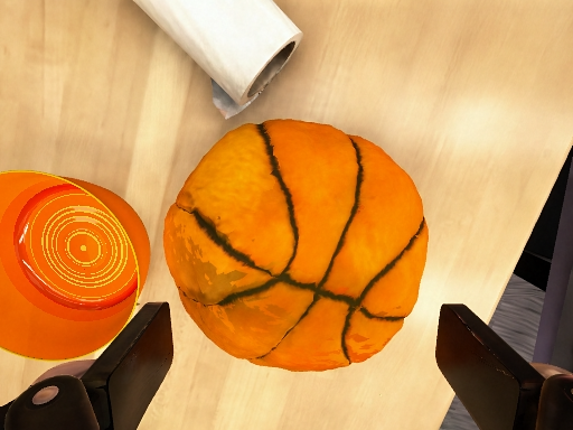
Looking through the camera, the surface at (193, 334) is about 260 millimeters away.
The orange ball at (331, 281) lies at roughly 139 millimeters from the camera.
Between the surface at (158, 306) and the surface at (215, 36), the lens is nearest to the surface at (158, 306).
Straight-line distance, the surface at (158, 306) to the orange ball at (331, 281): 69 millimeters.
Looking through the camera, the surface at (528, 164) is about 230 millimeters away.
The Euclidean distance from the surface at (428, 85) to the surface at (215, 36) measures 139 millimeters.
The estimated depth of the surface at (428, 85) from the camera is 220 millimeters.
